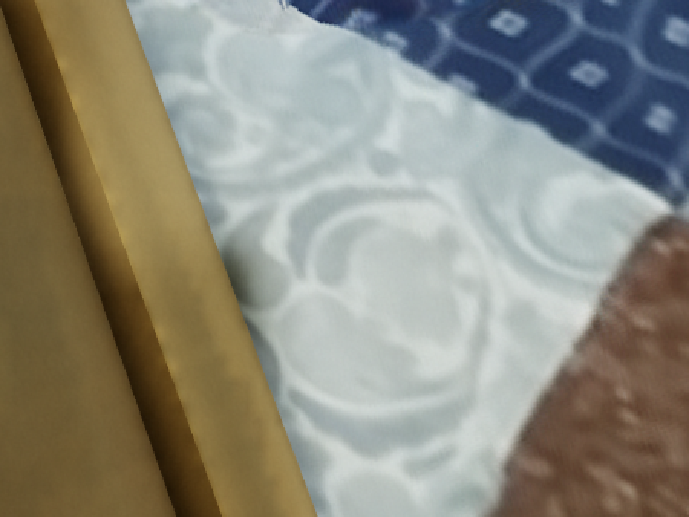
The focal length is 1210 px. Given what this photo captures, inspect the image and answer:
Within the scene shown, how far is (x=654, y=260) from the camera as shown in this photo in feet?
1.19

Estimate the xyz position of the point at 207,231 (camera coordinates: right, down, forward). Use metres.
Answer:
(-0.043, -0.008, 0.375)

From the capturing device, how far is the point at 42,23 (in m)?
0.30

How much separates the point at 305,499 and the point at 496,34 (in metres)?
0.15

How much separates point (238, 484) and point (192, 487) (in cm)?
2.1

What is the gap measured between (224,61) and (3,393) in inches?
7.13

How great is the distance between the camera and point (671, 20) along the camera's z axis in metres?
0.36

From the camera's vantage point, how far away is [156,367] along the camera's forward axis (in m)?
0.29

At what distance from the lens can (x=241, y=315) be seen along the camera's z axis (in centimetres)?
37.7

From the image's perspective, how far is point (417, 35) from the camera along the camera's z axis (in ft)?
1.22

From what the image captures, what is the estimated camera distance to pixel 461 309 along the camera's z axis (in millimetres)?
373

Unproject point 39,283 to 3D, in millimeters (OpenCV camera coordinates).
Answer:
(-66, 6, 259)

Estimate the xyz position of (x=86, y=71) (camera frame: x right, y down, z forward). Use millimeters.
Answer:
(-68, -50, 315)

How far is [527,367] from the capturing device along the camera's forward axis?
14.58 inches

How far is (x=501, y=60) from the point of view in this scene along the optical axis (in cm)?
36.9
